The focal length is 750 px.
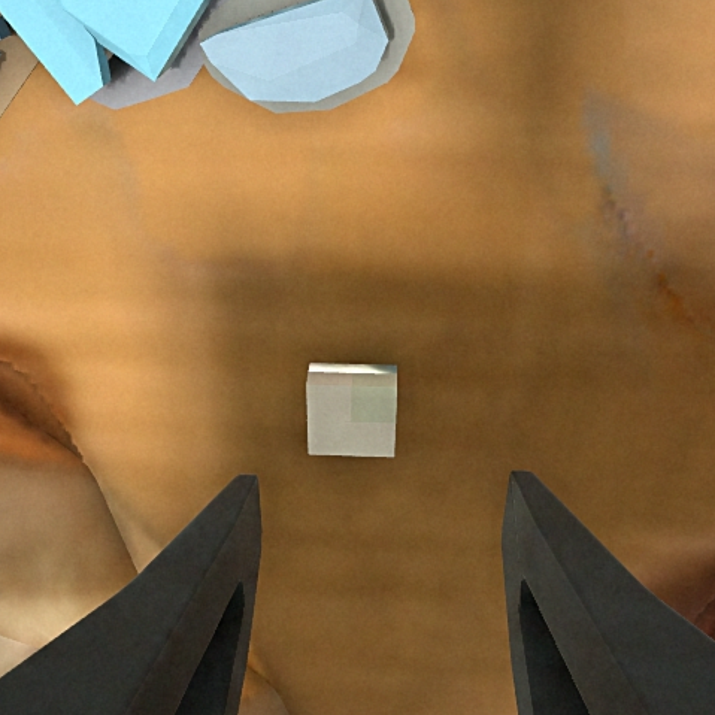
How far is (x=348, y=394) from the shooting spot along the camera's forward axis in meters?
0.126

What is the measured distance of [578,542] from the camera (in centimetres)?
8.6

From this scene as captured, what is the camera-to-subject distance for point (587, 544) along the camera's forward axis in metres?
0.085

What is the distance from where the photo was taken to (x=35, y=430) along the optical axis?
13.9 centimetres

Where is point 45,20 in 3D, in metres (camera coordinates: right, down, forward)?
(-0.039, -0.042, 0.090)

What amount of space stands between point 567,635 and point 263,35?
7.8cm

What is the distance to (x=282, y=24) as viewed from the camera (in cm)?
9.1

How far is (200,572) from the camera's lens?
0.271ft

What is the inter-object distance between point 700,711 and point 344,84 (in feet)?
0.255

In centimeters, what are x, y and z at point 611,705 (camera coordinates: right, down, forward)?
(2.2, 2.9, 6.7)

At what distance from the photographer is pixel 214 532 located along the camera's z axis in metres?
0.092

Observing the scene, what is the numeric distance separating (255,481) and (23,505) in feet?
0.155

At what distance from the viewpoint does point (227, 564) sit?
0.304 feet
